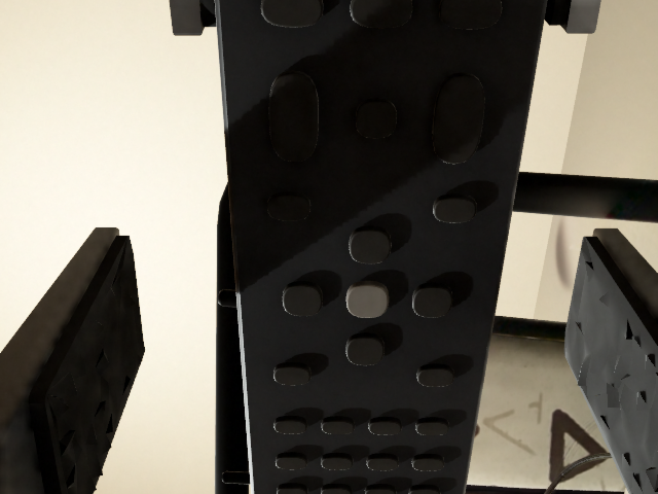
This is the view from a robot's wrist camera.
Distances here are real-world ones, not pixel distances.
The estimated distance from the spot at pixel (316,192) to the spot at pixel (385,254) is 0.015 metres.
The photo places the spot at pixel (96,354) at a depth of 0.110 metres.
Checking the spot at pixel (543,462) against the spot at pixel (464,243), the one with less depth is the spot at pixel (464,243).
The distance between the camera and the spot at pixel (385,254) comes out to 0.125 metres.
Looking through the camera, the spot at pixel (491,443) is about 0.603 metres away.
